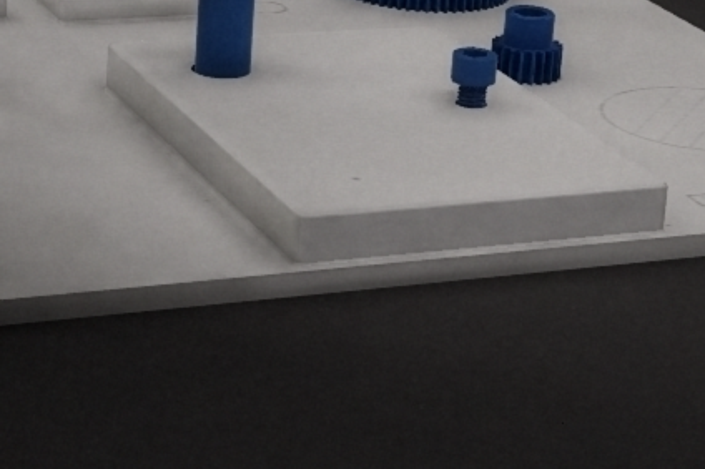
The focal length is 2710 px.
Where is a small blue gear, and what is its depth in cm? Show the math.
Pixel: (527, 59)
Edges: (492, 41), (563, 48)
Size in pixels = √((563 − 492)² + (48 − 41)²) = 71 px
True size ≈ 2.2 cm
Depth = focal length × true size / size in pixels = 2710 × 2.2 / 71 = 84.0 cm
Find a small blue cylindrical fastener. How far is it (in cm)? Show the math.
Pixel: (473, 72)
Edges: (473, 46), (473, 108)
Size in pixels = 108 − 46 = 62 px
True size ≈ 1.8 cm
Depth = focal length × true size / size in pixels = 2710 × 1.8 / 62 = 78.7 cm
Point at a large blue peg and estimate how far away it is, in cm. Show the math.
Pixel: (225, 24)
Edges: (197, 8), (254, 11)
Size in pixels = √((254 − 197)² + (11 − 8)²) = 57 px
True size ≈ 1.6 cm
Depth = focal length × true size / size in pixels = 2710 × 1.6 / 57 = 76.1 cm
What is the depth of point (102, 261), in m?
0.663
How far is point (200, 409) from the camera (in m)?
0.600
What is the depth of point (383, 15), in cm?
89.8
